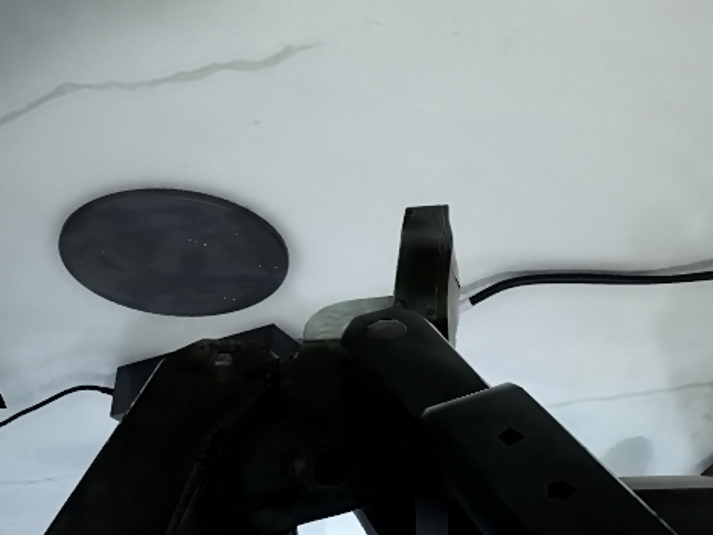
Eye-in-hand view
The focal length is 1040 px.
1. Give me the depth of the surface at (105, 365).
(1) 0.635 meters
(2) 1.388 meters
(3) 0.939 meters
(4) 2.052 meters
(1)
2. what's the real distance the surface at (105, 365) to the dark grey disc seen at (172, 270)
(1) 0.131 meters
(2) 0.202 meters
(1)
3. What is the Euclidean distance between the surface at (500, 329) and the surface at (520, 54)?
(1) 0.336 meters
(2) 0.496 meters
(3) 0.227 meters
(3)
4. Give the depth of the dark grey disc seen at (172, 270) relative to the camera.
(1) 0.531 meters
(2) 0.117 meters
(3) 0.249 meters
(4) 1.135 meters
(1)
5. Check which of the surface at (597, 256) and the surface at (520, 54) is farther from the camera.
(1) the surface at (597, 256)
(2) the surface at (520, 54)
(1)
